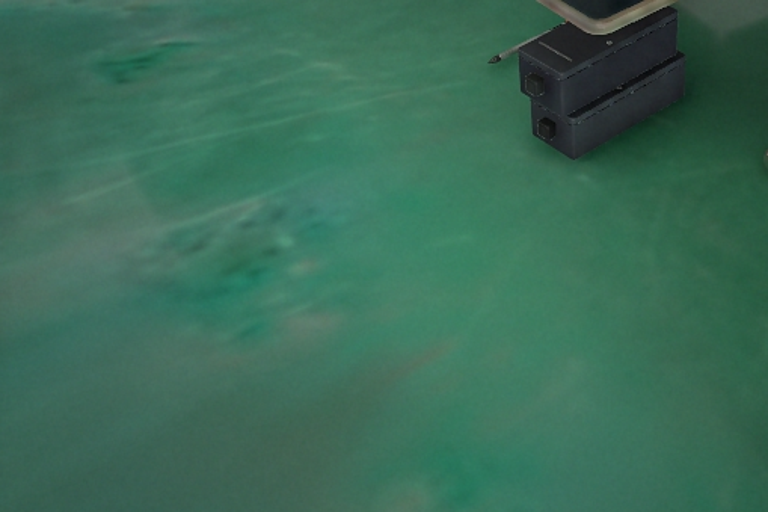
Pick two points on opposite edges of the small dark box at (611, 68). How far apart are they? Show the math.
Actual span: about 10.8 cm
Opposite edges: (520, 90), (674, 54)
Span in pixels = sqrt((674 - 520)^2 + (90 - 54)^2) = 158 px
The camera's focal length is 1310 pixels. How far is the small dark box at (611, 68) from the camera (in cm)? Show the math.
Depth = focal length * actual span / span in pixels = 1310 * 10.8 / 158 = 89.5 cm
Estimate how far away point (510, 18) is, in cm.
97.9
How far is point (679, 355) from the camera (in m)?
0.712
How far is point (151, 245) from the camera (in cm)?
81.4
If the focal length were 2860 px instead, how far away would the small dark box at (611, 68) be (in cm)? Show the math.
Depth = focal length * actual span / span in pixels = 2860 * 10.8 / 158 = 195.5 cm
